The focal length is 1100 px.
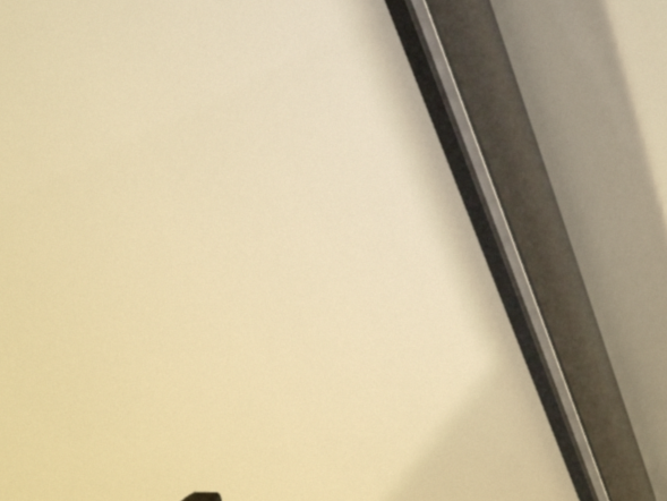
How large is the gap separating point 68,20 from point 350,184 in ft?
0.294

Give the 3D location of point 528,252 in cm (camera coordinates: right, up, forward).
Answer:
(4.5, 0.0, 25.2)

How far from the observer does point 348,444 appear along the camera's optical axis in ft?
1.289

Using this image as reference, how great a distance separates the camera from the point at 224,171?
331 millimetres

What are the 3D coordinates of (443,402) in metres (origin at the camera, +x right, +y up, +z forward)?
(0.037, -0.052, 0.375)

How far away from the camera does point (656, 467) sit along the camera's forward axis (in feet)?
1.257

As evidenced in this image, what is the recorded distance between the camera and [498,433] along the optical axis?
380mm

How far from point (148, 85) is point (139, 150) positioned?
22 mm

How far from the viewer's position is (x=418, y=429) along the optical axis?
38.4 cm

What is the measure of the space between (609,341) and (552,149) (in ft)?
0.250

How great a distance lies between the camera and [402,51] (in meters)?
0.299

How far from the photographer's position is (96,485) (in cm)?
42.1

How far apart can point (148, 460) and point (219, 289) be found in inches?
3.39

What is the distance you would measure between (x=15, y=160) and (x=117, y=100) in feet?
0.131

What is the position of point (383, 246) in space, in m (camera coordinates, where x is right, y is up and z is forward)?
(0.015, 0.001, 0.340)

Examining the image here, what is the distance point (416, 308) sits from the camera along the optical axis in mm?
352

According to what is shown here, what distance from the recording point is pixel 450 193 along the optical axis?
0.324 m

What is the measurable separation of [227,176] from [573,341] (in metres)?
0.114
